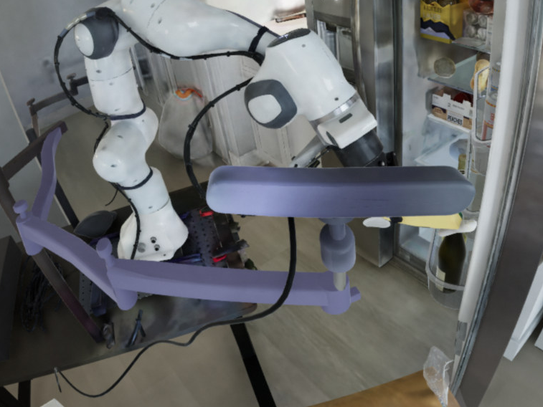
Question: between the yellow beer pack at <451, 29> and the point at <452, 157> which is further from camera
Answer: The point at <452, 157>

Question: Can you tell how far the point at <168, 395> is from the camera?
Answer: 166.7 cm

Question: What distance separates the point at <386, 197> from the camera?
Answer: 27.2 cm

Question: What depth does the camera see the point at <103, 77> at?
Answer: 87.2 cm

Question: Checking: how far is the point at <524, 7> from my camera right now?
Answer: 54.5 cm

